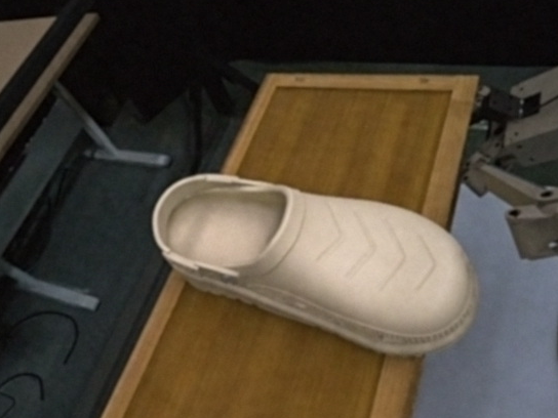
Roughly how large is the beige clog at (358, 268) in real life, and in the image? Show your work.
Real size ~ 25.3 cm
Edges: (160, 198), (476, 311)
Apparent size = sqrt((476 - 160)**2 + (311 - 198)**2) = 336 px
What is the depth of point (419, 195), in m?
0.382
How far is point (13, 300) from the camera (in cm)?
187.5
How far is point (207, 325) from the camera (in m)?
0.386
